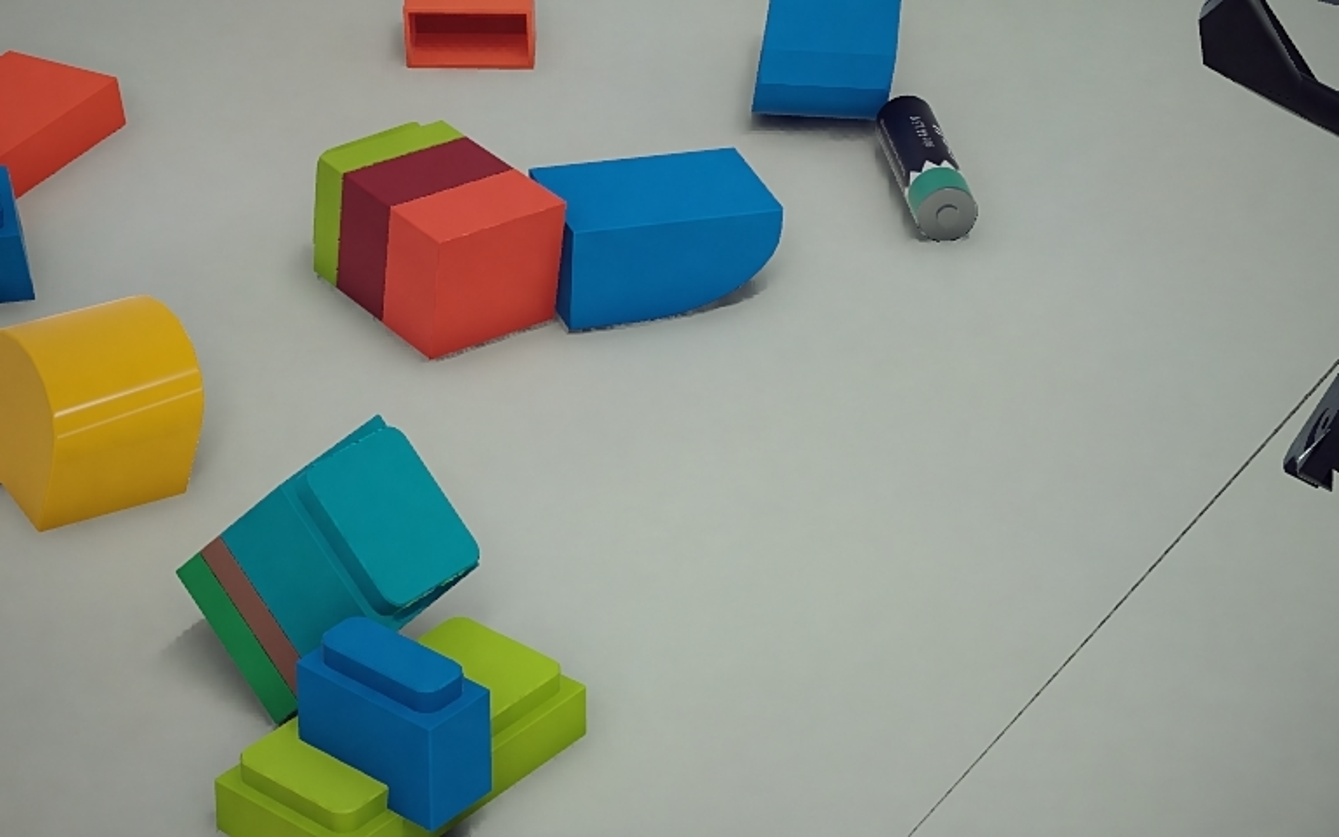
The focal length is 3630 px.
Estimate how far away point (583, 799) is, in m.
0.644
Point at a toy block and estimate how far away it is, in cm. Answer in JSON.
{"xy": [389, 721], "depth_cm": 61.8}
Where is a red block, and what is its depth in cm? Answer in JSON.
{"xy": [469, 241], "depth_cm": 75.9}
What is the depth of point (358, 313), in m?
0.794
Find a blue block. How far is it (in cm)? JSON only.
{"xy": [632, 218], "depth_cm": 78.0}
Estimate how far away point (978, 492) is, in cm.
73.4
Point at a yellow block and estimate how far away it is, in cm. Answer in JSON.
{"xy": [84, 405], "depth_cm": 71.3}
